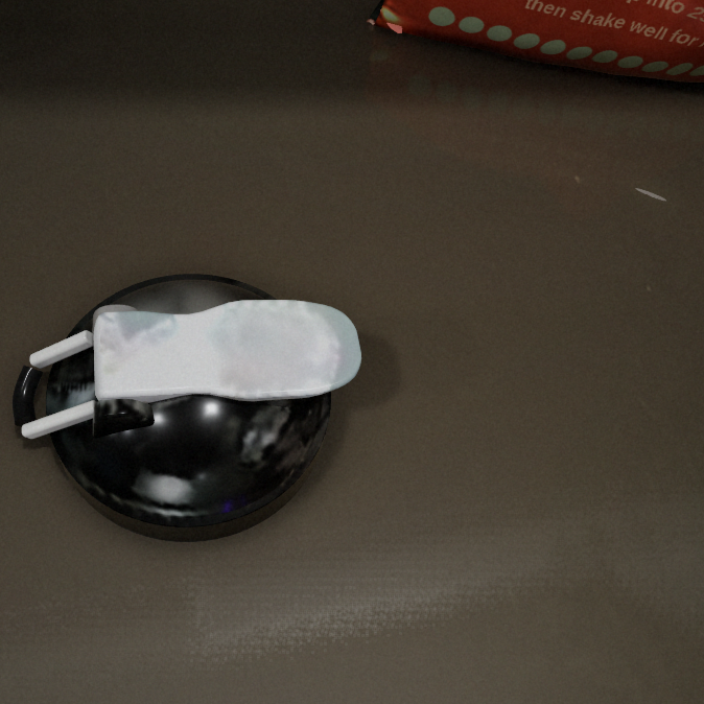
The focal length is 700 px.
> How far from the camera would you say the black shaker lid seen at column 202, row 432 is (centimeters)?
I'd say 21.4cm.
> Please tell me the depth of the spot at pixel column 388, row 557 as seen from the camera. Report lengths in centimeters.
That's 24.4cm.
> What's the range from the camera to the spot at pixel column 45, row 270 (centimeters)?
Estimated at 27.3cm.
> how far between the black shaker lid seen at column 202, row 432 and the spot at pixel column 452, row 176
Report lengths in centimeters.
Around 18.7cm, point to point.
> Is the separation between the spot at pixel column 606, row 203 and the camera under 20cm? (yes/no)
No.
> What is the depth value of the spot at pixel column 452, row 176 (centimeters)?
I'd estimate 33.4cm.
